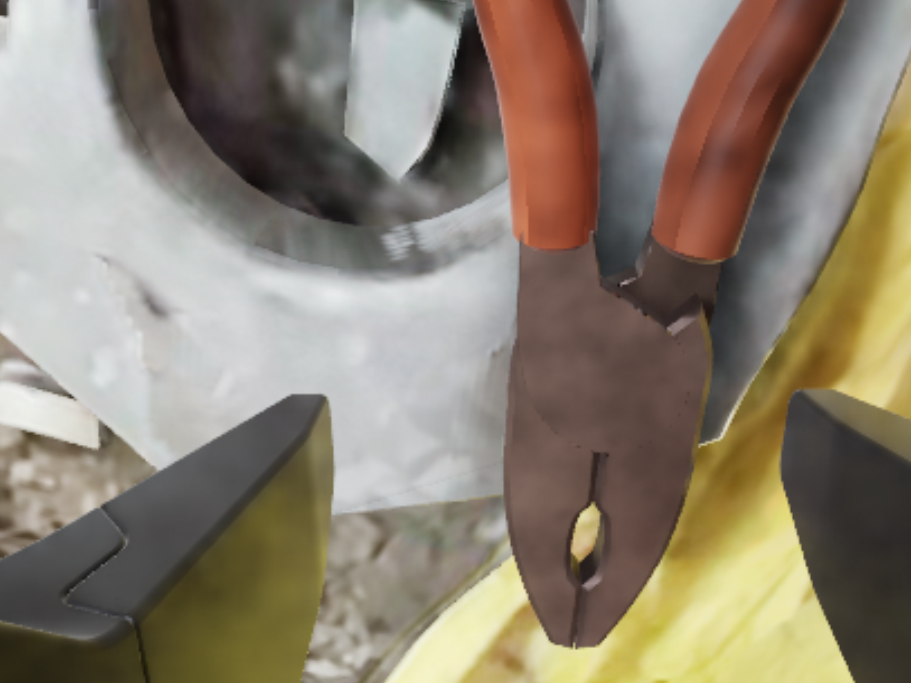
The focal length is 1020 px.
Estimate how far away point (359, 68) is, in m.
0.181
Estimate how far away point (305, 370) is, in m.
0.174
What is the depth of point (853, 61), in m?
0.149
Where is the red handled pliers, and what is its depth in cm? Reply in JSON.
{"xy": [574, 345], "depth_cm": 15.3}
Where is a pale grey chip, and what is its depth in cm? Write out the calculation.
Pixel: (406, 86)
Opposite edges: (349, 75), (447, 94)
Apparent size = sqrt((447 - 349)^2 + (94 - 75)^2) = 100 px
Real size: about 1.8 cm
Distance = focal length * real size / apparent size = 1020 * 1.8 / 100 = 18.4 cm
